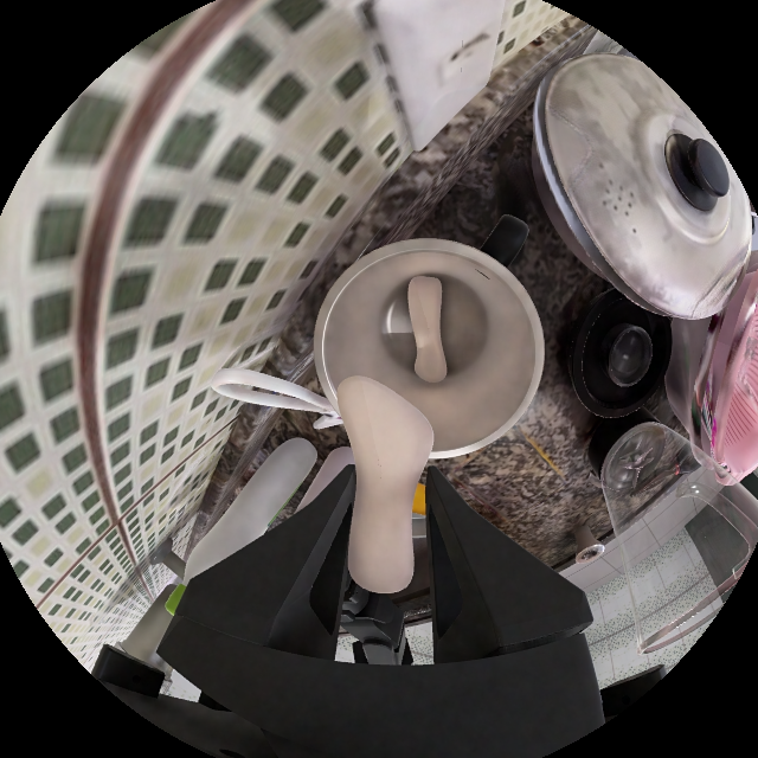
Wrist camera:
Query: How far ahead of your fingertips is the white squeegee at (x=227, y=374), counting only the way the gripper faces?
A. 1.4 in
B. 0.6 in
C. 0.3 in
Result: A
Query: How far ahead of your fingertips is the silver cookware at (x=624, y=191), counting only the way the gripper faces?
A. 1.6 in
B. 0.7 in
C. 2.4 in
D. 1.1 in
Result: C
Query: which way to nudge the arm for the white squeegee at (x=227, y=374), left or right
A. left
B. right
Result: A
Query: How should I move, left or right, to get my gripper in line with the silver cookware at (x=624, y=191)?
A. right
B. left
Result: A
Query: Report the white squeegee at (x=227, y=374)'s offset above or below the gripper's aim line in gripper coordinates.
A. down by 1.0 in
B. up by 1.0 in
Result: B
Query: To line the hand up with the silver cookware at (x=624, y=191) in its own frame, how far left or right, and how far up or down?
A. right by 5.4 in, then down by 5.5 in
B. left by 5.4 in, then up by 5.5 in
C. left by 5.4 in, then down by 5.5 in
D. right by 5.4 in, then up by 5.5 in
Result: D
